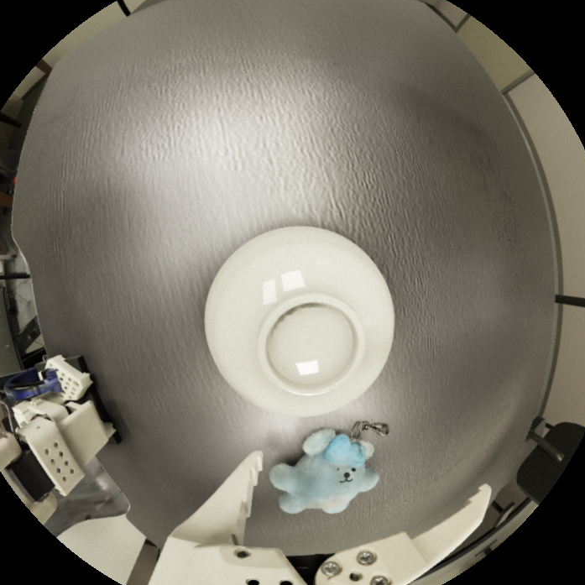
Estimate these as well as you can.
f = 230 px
Q: Which is nearest the camera out of the spot at pixel (359,464) and the spot at pixel (535,334)?
A: the spot at pixel (359,464)
Q: Which is nearest the camera out of the light blue doll seen at (331,470) and the spot at pixel (389,178)?
A: the light blue doll seen at (331,470)
Q: Which is nearest the camera out of the spot at pixel (41,287) and the white bowl seen at (305,310)?
A: the white bowl seen at (305,310)
Q: Which is nearest the camera out of the spot at pixel (176,170) and the spot at pixel (286,420)?
A: the spot at pixel (176,170)
Q: What distance separates the spot at pixel (357,167) from the camera?
A: approximately 6.1 inches
